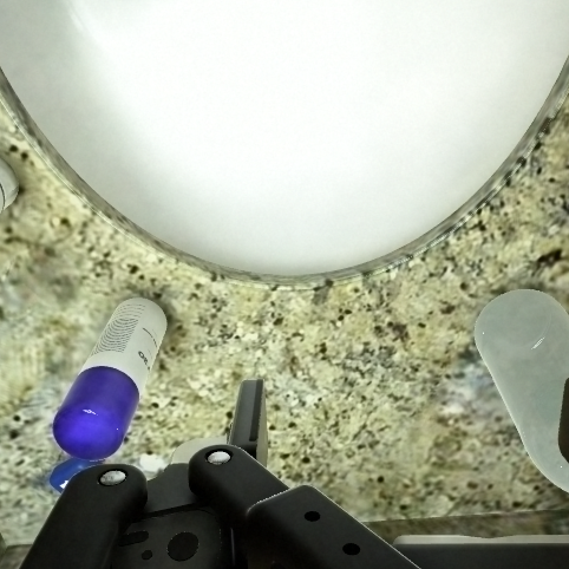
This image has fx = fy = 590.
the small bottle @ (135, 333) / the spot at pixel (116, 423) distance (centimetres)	7.3
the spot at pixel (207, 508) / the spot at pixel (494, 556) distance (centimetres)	5.0
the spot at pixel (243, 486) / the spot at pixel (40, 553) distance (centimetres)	3.3
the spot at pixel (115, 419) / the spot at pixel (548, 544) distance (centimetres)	23.9
